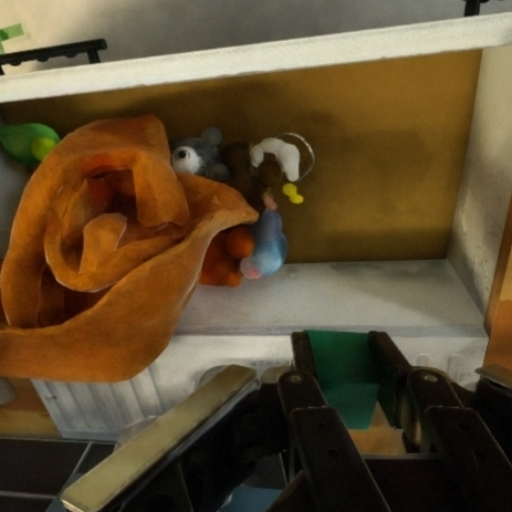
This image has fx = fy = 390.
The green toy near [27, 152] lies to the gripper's left.
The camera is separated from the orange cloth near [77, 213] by 221 millimeters.
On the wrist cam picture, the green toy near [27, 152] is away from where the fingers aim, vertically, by 87 millimeters up.
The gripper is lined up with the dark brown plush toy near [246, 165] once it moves 43 millimeters left and 79 millimeters up.
